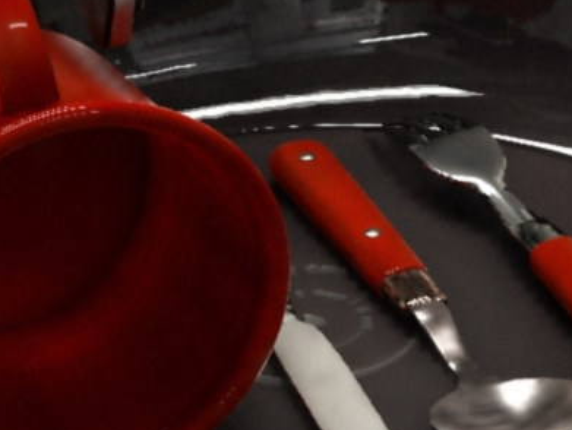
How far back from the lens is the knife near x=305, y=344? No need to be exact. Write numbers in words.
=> forty-eight centimetres
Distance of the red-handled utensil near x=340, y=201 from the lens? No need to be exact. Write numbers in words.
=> fifty-three centimetres
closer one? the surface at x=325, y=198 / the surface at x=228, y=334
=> the surface at x=228, y=334
